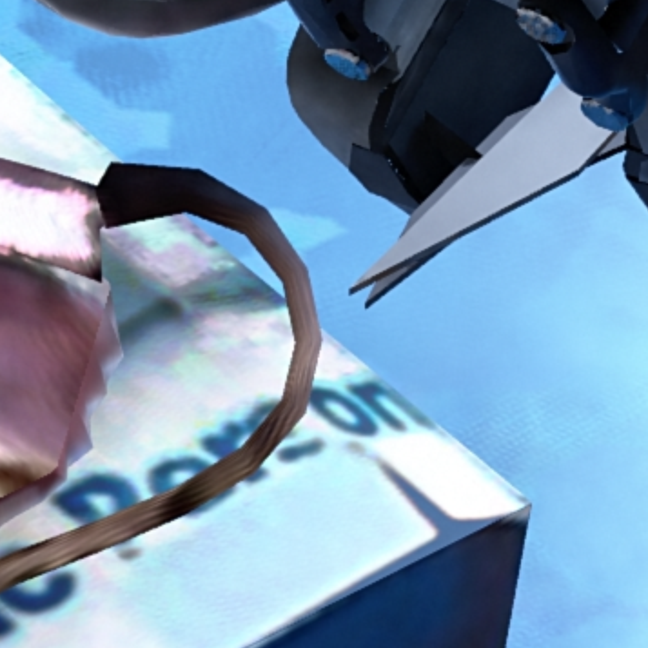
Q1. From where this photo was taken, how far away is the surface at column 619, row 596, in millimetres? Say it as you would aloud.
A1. six hundred seventy-six millimetres

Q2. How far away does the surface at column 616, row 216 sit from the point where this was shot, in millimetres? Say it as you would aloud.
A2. seven hundred fifty-five millimetres

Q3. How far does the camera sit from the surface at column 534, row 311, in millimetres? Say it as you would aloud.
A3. seven hundred thirty-three millimetres

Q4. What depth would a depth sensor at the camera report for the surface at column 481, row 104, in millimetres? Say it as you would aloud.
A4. six hundred forty millimetres

